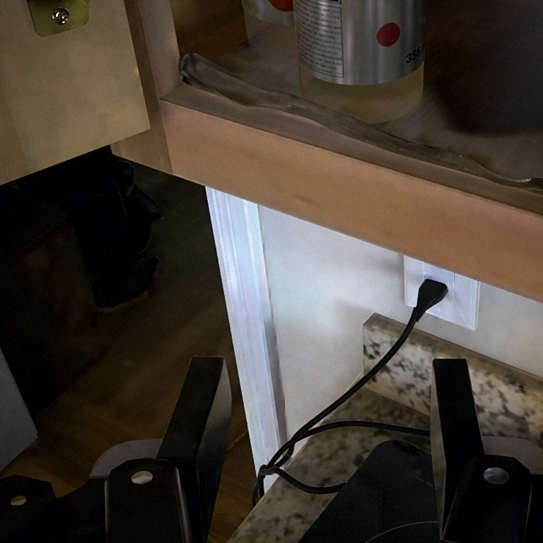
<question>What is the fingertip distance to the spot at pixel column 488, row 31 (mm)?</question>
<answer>287 mm</answer>
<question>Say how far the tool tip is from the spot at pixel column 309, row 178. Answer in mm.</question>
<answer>179 mm</answer>
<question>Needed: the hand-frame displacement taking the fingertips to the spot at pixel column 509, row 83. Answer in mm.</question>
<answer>74 mm to the right, 25 mm up, 219 mm forward</answer>
